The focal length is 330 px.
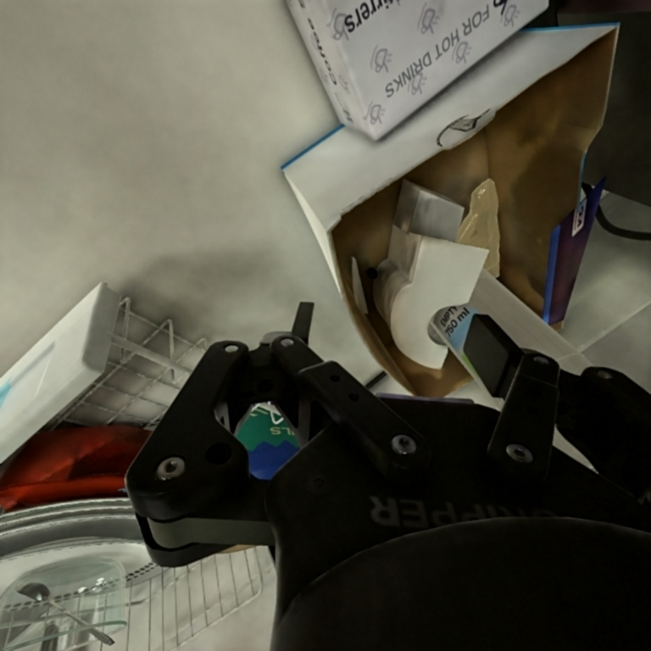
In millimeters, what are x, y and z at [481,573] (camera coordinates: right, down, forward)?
(17, 27, 35)

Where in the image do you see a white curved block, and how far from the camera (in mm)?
(431, 253), 285 mm

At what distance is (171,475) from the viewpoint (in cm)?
6.6

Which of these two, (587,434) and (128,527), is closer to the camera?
(587,434)

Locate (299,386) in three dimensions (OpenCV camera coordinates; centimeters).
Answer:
(-0.8, 1.9, 10.0)

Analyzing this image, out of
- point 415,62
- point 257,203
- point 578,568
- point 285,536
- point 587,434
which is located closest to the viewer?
point 578,568

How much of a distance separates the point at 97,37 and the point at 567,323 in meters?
0.55

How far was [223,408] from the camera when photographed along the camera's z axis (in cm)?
9.3

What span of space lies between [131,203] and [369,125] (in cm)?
19.9

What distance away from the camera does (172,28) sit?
214 mm

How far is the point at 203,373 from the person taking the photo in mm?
97

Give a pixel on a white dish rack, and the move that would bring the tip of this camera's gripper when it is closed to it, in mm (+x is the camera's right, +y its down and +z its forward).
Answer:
(79, 349), offset (-192, 20, 42)

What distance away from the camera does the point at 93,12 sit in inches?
7.78

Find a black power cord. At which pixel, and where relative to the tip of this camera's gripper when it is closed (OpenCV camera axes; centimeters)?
[606,226], offset (28.2, -10.6, 19.5)

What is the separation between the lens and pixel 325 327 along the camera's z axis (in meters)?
0.45

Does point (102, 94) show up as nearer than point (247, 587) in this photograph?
Yes

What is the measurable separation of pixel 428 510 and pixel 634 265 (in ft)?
1.71

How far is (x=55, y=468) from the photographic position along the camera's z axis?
34.8cm

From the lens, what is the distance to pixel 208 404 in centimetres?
8.5

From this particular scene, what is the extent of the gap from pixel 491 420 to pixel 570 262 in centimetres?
32.3
